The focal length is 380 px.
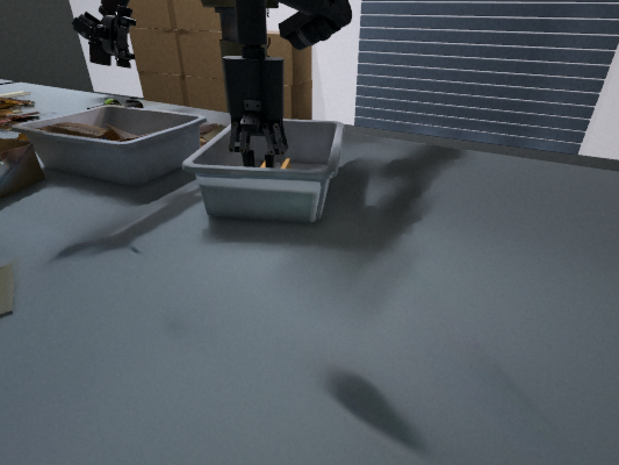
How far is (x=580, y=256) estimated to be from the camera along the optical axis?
536mm

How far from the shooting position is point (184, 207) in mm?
671

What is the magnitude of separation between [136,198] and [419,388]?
1.920ft

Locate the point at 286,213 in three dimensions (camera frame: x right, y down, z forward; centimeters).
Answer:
(-3.7, -3.1, 61.7)

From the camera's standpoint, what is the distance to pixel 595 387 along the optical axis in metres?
0.349

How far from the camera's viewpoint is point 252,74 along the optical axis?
24.34 inches

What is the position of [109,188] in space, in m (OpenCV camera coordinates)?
(-0.382, -0.083, 0.739)

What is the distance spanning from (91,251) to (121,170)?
0.241 m

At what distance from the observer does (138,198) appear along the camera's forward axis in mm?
704

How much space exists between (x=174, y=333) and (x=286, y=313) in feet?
0.399

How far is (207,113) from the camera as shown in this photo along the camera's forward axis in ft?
4.143

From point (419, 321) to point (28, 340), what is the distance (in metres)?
0.419

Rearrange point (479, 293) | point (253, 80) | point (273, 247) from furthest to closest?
1. point (253, 80)
2. point (273, 247)
3. point (479, 293)

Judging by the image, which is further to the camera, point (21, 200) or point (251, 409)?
point (21, 200)

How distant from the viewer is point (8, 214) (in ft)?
2.130

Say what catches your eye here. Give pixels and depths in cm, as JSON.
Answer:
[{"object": "plastic tub", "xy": [81, 152], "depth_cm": 75.8}]

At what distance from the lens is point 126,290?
477 mm

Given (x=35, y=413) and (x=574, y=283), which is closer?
(x=35, y=413)
